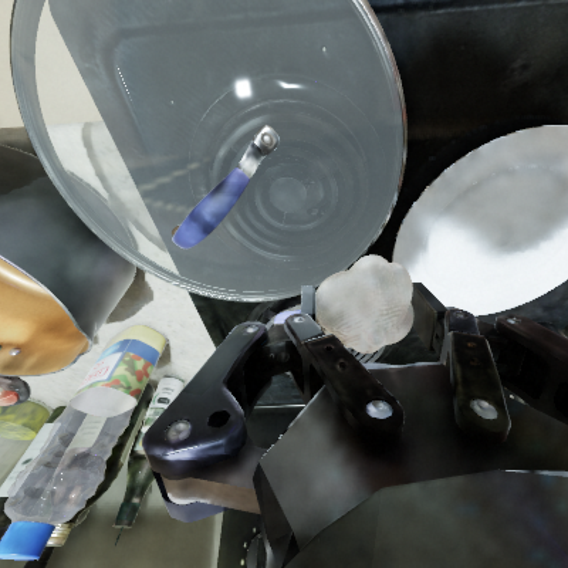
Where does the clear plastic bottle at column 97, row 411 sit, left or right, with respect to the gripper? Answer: left
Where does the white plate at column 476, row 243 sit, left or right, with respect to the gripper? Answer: right
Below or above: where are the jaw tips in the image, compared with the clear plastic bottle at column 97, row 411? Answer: above
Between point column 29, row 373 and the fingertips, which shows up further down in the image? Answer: point column 29, row 373
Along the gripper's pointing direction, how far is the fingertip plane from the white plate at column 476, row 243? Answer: 0.151m
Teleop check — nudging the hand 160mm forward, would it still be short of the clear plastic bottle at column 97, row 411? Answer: no
